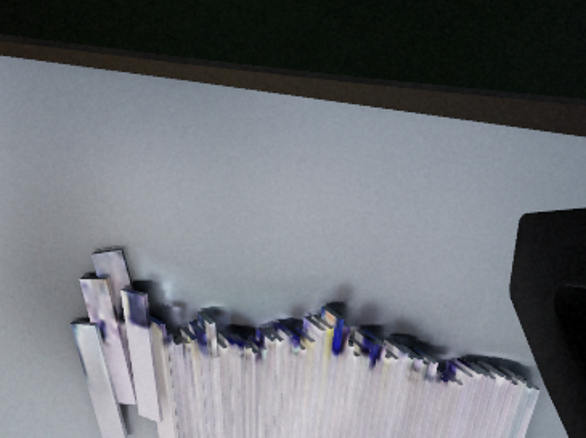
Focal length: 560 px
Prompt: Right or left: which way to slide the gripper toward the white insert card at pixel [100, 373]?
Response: The white insert card at pixel [100, 373]? left.

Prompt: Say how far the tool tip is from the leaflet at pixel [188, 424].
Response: It's 26.9 cm.

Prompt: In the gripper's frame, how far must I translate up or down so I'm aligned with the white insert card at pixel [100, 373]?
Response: You'd move 15.8 cm down.

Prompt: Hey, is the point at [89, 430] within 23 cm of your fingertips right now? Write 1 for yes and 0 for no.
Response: 0

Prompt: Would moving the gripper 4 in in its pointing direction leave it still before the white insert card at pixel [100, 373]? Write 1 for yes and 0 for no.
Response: 1

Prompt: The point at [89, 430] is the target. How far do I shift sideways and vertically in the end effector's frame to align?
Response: It's 11.5 cm left and 20.6 cm down in the gripper's frame.

